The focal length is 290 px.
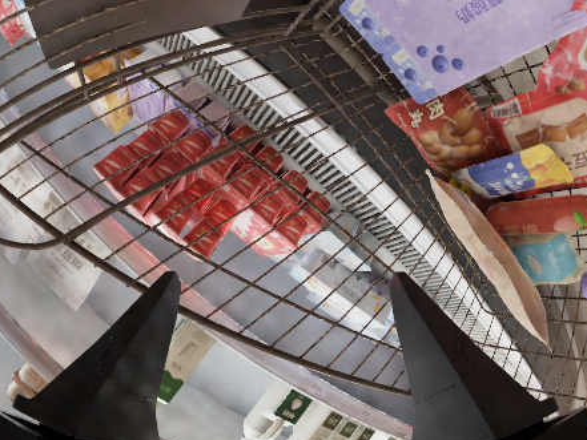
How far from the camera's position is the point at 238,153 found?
1.692 ft

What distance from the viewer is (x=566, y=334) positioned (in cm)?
81.5

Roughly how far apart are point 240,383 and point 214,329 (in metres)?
1.024

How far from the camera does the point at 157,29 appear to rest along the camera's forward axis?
16.0 centimetres

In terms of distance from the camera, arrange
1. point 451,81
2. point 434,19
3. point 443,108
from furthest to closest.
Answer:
1. point 443,108
2. point 451,81
3. point 434,19

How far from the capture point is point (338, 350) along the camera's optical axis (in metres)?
1.269

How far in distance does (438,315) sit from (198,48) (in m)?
0.264

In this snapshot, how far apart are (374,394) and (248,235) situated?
1.201 meters

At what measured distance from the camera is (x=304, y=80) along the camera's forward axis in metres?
0.439

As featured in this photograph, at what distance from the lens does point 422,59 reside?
0.732 ft

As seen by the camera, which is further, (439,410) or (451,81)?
(451,81)

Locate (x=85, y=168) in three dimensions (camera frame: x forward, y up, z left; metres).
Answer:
(0.962, 0.204, 0.832)

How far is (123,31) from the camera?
0.141m

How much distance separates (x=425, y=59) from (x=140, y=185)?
1.395 ft

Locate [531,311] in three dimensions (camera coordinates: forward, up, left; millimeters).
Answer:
(206, -89, -226)

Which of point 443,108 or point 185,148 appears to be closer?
point 443,108

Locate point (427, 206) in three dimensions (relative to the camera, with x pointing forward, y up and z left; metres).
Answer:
(0.503, 0.023, -0.247)

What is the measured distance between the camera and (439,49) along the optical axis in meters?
0.205

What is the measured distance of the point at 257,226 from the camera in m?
0.574

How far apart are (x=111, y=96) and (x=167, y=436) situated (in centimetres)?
80.9

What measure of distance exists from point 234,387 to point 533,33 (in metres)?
1.316

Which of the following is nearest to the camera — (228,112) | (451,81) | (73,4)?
(73,4)

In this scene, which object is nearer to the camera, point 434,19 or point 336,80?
point 434,19
